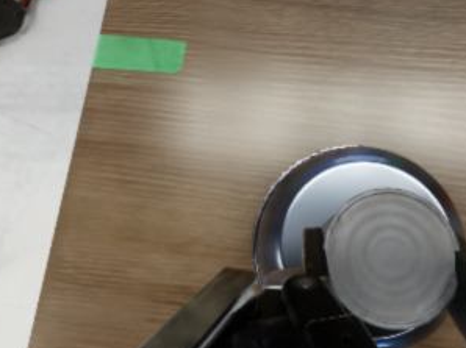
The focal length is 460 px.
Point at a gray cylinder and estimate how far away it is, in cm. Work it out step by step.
Location: (372, 255)
Edge pixels: (390, 187), (390, 329)
Span in the image = 329 − 187 = 142 px
Physical span ≈ 4.3 cm
Depth = focal length × physical span ÷ span in the image = 460 × 4.3 ÷ 142 = 13.9 cm
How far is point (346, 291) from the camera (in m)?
0.14
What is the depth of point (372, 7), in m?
0.30
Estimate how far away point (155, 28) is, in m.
0.30
